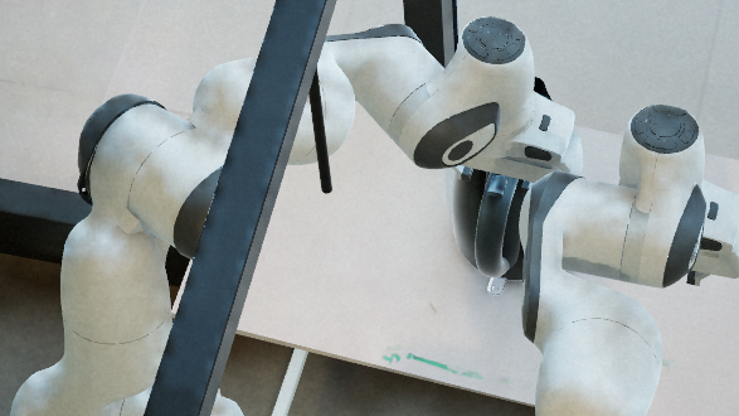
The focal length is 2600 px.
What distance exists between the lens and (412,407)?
3.986 metres

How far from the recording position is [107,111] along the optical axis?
2596 millimetres

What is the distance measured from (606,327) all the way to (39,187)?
1.820 metres

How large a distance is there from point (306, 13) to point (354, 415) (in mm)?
1971

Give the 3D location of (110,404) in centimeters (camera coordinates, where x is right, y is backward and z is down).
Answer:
(-26.7, -268.0, 20.1)

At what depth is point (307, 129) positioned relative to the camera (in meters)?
2.622

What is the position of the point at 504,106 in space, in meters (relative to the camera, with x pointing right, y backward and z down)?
(0.149, -2.872, -0.112)

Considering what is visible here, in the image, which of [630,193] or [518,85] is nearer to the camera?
[630,193]

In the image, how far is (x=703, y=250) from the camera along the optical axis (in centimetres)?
277.2

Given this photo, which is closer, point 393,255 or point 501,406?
point 393,255

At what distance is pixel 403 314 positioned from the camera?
323.0cm

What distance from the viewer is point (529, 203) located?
2.650m

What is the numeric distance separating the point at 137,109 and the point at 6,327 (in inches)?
61.62

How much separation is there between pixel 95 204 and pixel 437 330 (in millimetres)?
730

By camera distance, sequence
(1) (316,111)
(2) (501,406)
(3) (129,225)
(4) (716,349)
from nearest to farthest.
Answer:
(1) (316,111) → (3) (129,225) → (4) (716,349) → (2) (501,406)

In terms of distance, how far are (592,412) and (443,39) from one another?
1.091 meters

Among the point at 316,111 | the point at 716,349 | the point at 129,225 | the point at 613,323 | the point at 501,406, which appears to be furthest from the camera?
the point at 501,406

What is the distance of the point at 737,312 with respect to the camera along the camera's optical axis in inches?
126.25

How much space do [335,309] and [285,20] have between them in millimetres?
1202

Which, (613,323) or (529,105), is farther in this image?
(529,105)

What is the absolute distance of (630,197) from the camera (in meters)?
2.636

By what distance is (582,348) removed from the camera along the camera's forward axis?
2377 millimetres

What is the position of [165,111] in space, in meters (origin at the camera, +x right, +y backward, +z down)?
(-0.204, -2.606, -0.096)
